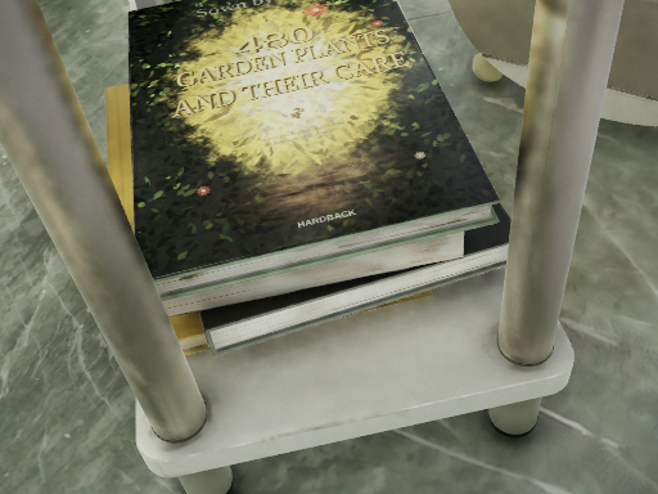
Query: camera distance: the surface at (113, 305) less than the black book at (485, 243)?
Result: Yes.
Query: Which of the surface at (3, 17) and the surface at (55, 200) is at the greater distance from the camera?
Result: The surface at (55, 200).
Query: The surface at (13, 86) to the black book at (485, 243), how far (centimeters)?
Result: ~22.0 centimeters.
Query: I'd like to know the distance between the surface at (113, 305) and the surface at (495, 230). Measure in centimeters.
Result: ~18.0 centimeters.
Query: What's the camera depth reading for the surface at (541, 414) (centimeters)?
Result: ~39.6 centimeters.
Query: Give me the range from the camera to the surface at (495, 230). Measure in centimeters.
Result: ~35.3 centimeters.
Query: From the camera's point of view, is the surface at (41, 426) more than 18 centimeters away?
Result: Yes.
